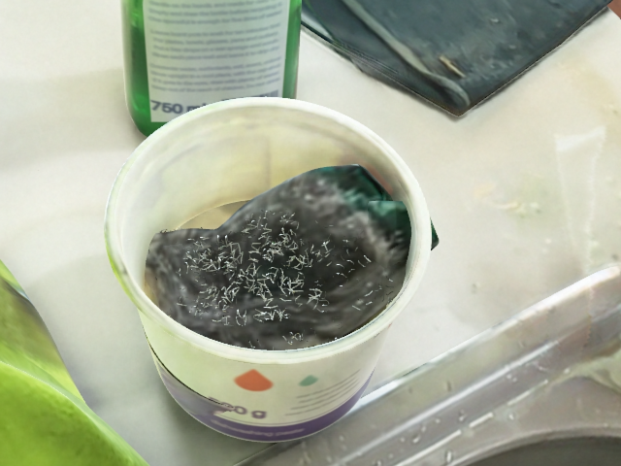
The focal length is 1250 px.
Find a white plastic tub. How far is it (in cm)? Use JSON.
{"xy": [327, 379], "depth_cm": 44.1}
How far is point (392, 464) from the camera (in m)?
0.484
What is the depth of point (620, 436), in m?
0.500
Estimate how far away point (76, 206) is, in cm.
54.4
